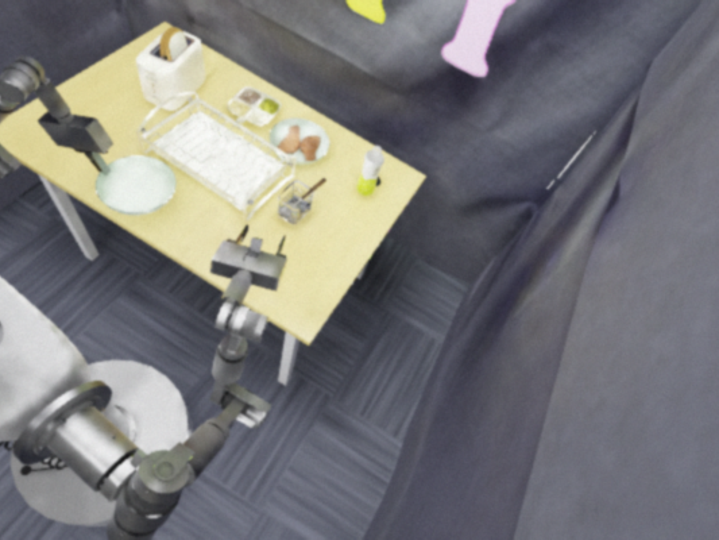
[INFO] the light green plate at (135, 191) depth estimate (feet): 5
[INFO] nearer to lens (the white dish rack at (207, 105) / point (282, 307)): point (282, 307)
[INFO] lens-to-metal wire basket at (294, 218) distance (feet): 5
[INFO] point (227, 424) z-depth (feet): 4
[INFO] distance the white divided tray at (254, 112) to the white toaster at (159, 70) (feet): 1
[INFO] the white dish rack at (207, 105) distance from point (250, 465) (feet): 4
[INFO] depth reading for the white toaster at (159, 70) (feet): 5
